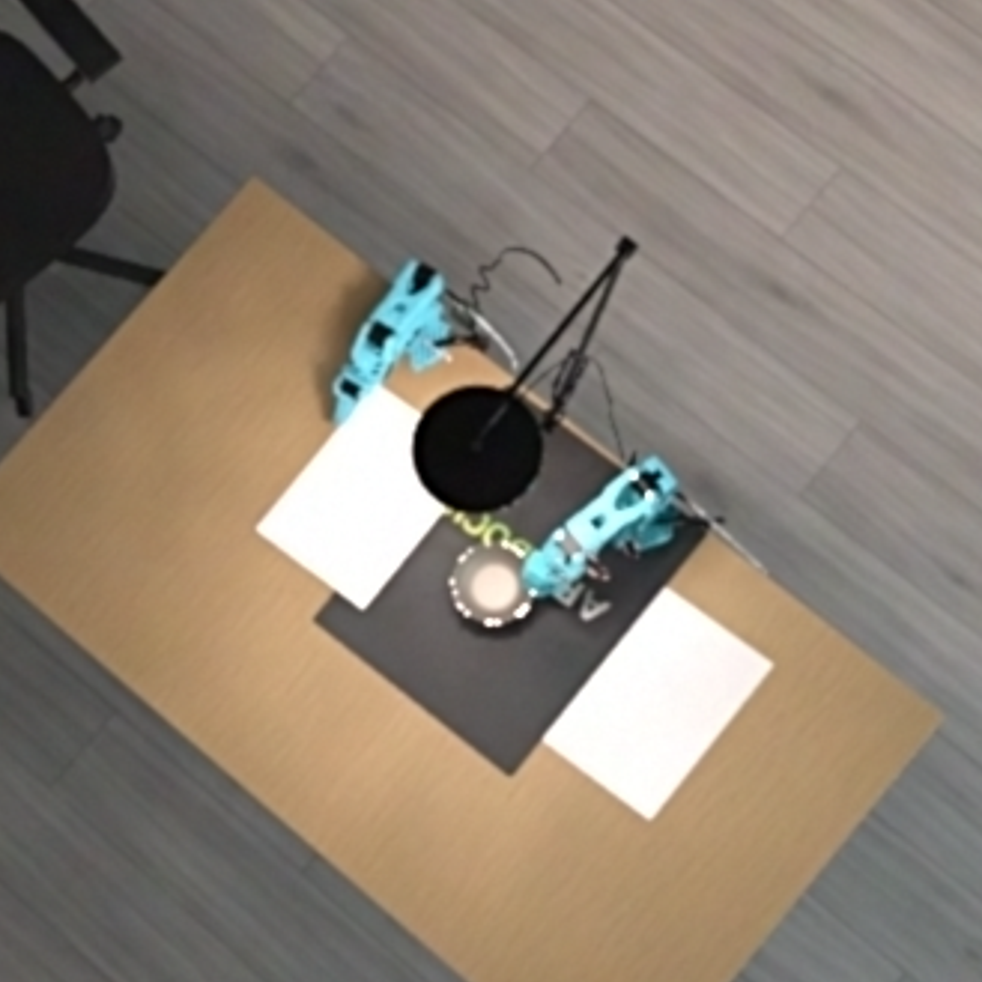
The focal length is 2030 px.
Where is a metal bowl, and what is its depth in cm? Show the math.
Pixel: (476, 577)
Edges: (493, 543), (493, 623)
Span in the image = 623 - 543 = 80 px
Real span ≈ 12.1 cm
Depth = focal length · real span / span in the image = 2030 · 12.1 / 80 = 307.0 cm
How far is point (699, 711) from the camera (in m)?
3.020
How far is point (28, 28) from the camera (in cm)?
418.7
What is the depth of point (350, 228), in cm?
402.2
